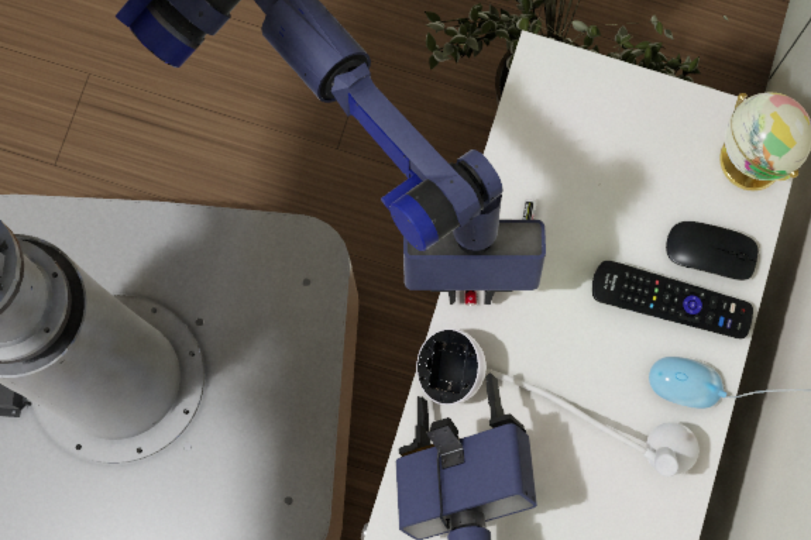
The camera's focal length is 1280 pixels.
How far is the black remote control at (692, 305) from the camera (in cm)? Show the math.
True size: about 19.9 cm
Endpoints: (592, 278), (751, 321)
Size in the image = sqrt((751 - 592)^2 + (321 - 278)^2) = 165 px
Distance from the camera = focal length * true size / size in the image = 1280 * 19.9 / 165 = 154.4 cm
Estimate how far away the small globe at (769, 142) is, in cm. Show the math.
True size: about 9.9 cm
Endpoints: (725, 132), (809, 152)
Size in the image = sqrt((809 - 725)^2 + (152 - 132)^2) = 86 px
Distance from the camera = focal length * true size / size in the image = 1280 * 9.9 / 86 = 147.3 cm
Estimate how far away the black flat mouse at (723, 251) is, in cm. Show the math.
True size: about 11.2 cm
Endpoints: (667, 238), (757, 260)
Size in the image = sqrt((757 - 667)^2 + (260 - 238)^2) = 93 px
Distance from the camera = focal length * true size / size in the image = 1280 * 11.2 / 93 = 154.2 cm
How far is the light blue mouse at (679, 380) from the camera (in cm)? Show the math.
True size: about 9.4 cm
Endpoints: (649, 373), (726, 392)
Size in the image = sqrt((726 - 649)^2 + (392 - 373)^2) = 79 px
Distance from the camera = focal length * true size / size in the image = 1280 * 9.4 / 79 = 152.3 cm
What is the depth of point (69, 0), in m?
2.32
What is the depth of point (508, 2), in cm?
238.9
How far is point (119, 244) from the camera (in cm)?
192.7
